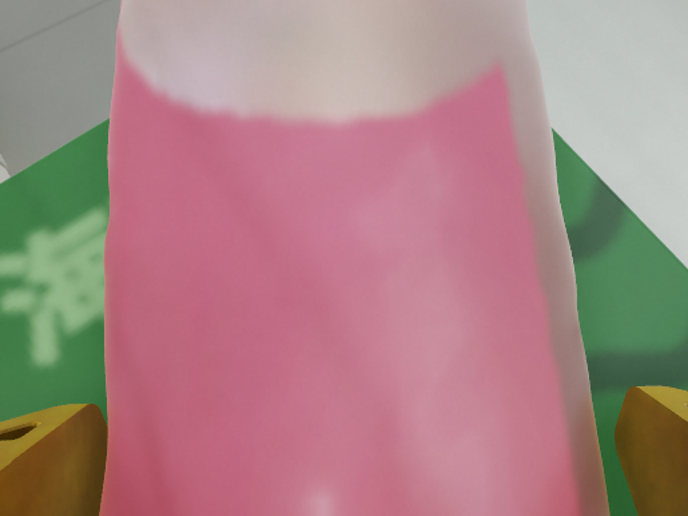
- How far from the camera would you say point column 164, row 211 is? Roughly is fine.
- Roughly 8 centimetres.
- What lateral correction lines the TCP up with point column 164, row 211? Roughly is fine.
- 3 centimetres to the left.
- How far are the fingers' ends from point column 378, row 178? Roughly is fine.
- Roughly 4 centimetres.
